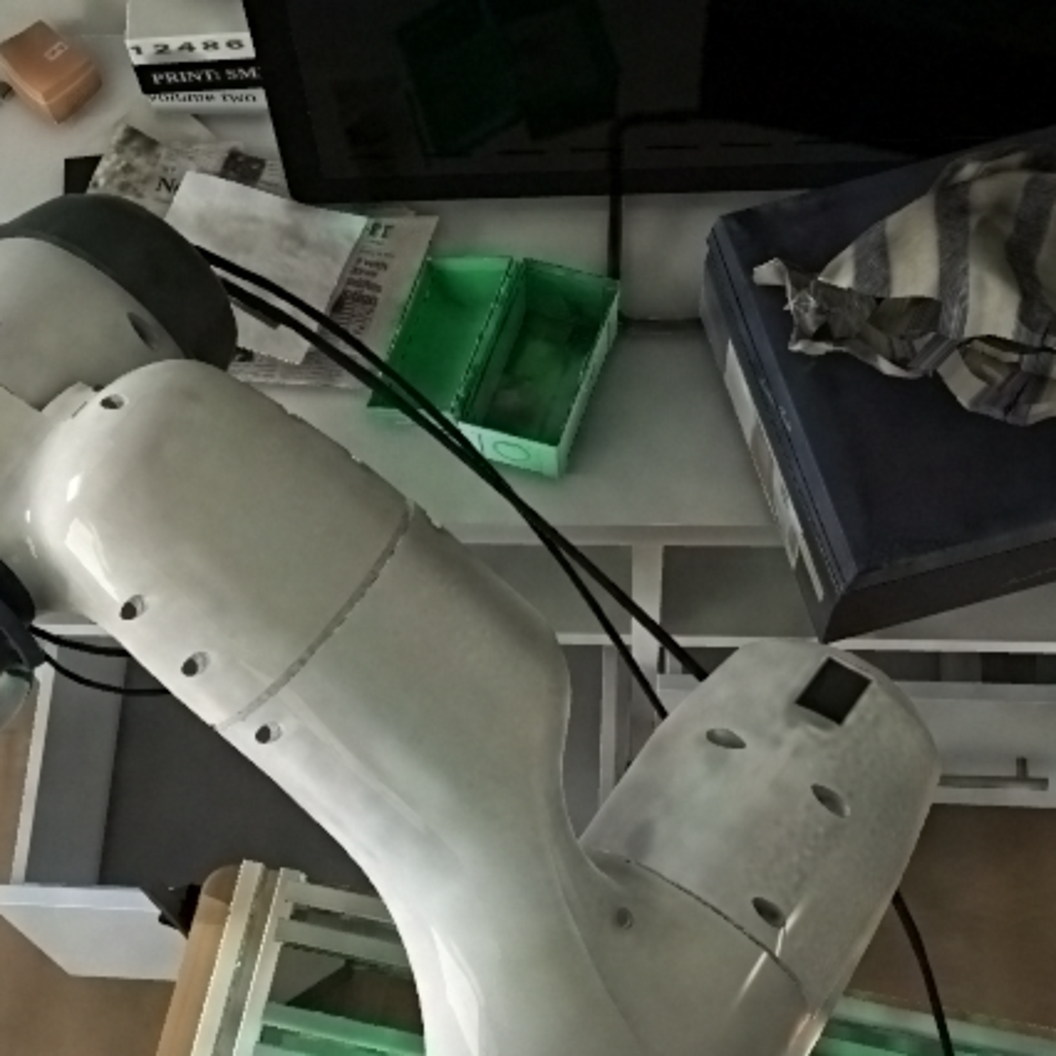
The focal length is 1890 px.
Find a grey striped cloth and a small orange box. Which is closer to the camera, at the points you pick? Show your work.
Grey striped cloth: pixel (997, 283), depth ≈ 110.3 cm
Small orange box: pixel (55, 68), depth ≈ 152.6 cm
Compare the depths: 110.3 < 152.6
Answer: grey striped cloth
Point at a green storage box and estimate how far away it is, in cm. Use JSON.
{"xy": [487, 323], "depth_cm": 135.2}
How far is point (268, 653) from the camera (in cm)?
63.8
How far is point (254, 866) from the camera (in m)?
1.132
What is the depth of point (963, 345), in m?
1.141
